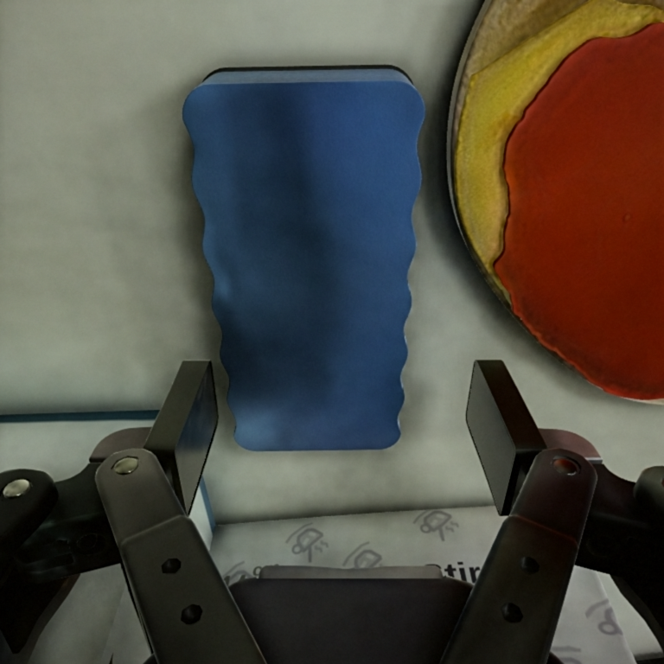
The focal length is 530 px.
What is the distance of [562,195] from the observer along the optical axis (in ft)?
0.433

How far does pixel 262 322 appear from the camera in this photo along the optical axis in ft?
0.462

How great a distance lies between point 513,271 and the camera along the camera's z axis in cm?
14.4

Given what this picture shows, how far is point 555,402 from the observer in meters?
0.184

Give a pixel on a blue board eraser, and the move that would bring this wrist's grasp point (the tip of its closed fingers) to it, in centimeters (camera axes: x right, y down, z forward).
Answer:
(306,339), offset (-1.0, -1.0, -1.4)

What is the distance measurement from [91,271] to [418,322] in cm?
9.9

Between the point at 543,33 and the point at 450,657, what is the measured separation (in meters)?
0.117

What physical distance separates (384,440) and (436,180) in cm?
7.8

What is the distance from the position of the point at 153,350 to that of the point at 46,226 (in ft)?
0.156

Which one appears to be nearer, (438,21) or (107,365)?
(438,21)

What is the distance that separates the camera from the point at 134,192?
0.143 m

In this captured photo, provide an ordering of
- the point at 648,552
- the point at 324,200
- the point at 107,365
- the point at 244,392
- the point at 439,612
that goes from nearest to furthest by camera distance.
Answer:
the point at 439,612, the point at 648,552, the point at 324,200, the point at 244,392, the point at 107,365

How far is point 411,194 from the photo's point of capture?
122 millimetres

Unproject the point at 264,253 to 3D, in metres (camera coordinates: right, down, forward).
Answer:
(-0.016, -0.019, 0.130)

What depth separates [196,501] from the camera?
7.60 inches

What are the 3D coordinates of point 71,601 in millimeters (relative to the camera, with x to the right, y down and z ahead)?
(-61, 63, 125)

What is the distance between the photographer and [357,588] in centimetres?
8.4
